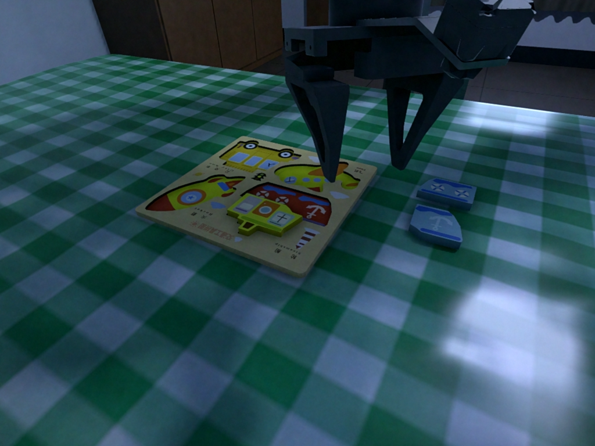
Estimate, in the real 3D scene, the distance from the wooden puzzle board at column 304, row 183 to pixel column 429, row 222. Give it in cm. Roughly is fine. 13
Estimate, in the real 3D scene, the distance from pixel column 58, row 348 to pixel column 150, row 375. Give it in cm. Roughly is fine. 7
Estimate, in the real 3D scene, the distance from pixel column 566, row 417 to pixel column 213, row 405. Give it in cm. Roughly is fine. 19
Estimate, in the real 3D scene, the distance from pixel column 246, row 140 to pixel column 258, row 169. Give it in cm. Roughly is fine. 8
